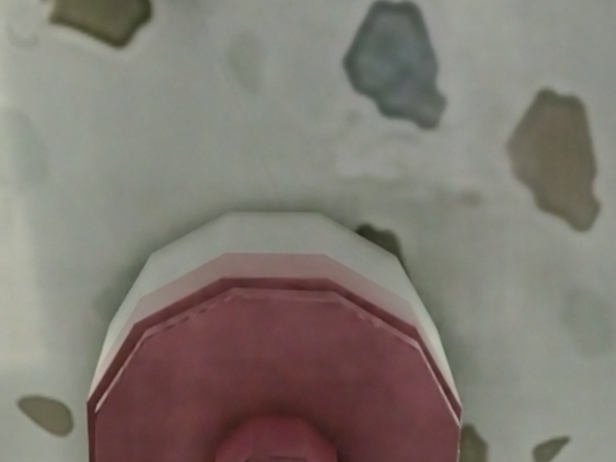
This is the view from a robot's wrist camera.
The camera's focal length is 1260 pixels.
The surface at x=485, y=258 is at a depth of 0.183 metres.
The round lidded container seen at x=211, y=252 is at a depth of 0.166 metres.
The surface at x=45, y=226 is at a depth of 0.180 metres.
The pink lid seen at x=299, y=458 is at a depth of 0.146 metres.
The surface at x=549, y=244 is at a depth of 0.183 metres.
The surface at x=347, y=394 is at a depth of 0.156 metres.
